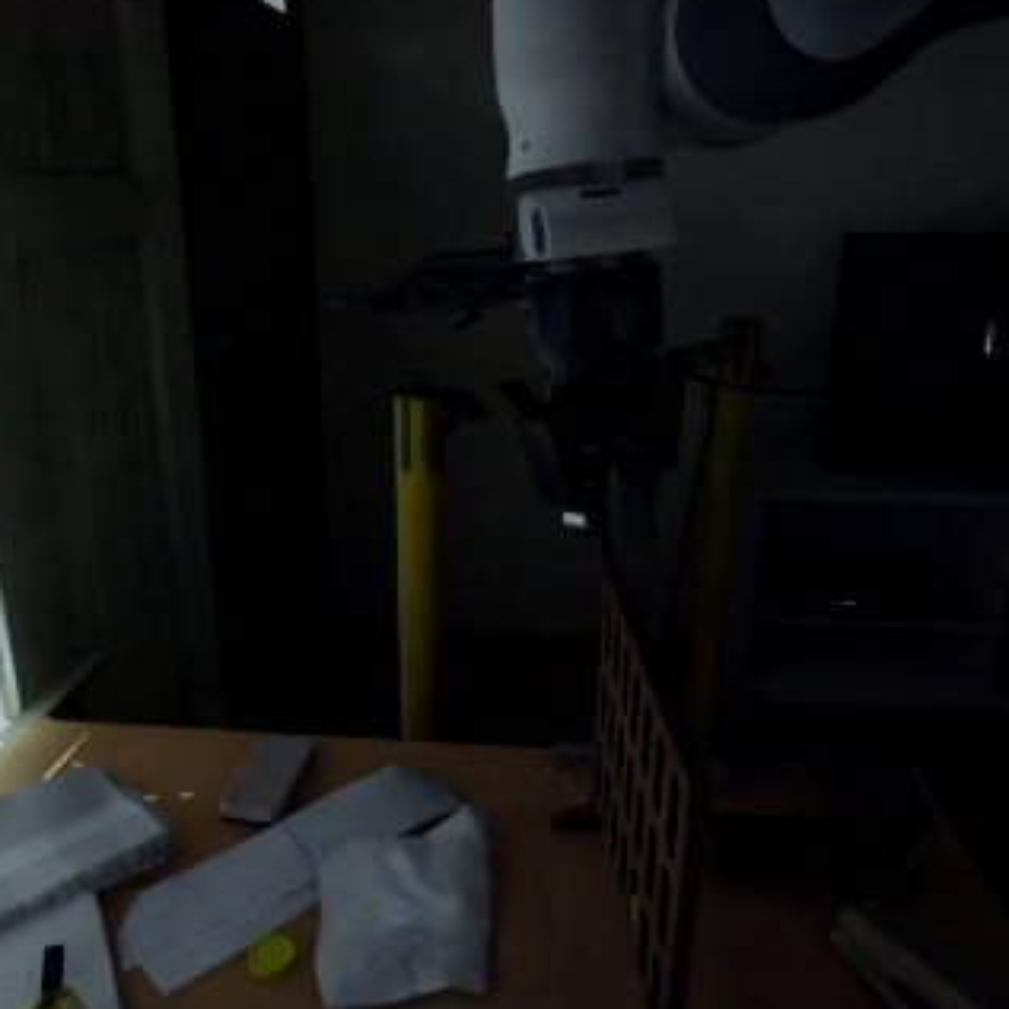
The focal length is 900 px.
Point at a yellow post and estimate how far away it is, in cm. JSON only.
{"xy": [418, 536], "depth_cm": 115.3}
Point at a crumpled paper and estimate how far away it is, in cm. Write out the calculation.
Position in the image: (405, 908)
Edge pixels: (322, 915), (490, 898)
Span in pixels = √((490 − 322)² + (915 − 898)²) = 169 px
Physical span ≈ 12.8 cm
Depth = focal length × physical span / span in pixels = 900 × 12.8 / 169 = 68.2 cm
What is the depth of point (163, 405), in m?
1.331
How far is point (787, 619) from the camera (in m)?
2.035
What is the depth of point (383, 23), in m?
2.132
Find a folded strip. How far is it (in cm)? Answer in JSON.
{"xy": [198, 956], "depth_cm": 64.4}
